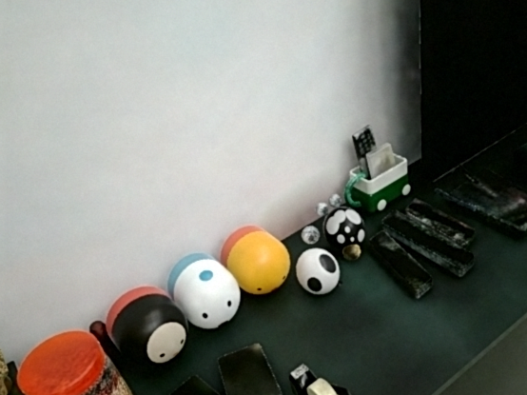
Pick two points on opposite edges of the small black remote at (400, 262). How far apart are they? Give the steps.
Actual size ≈ 4.4 cm
Edge pixels: (391, 272), (409, 255)
Size in the image = √((409 − 391)² + (272 − 255)²) = 25 px
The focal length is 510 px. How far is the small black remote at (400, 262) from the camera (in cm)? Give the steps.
Distance = focal length × actual size / size in the image = 510 × 4.4 / 25 = 89.8 cm
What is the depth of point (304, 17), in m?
0.845
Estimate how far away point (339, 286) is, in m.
0.893
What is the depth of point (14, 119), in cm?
65.2
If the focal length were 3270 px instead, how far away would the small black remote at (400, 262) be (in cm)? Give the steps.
Distance = focal length × actual size / size in the image = 3270 × 4.4 / 25 = 575.5 cm
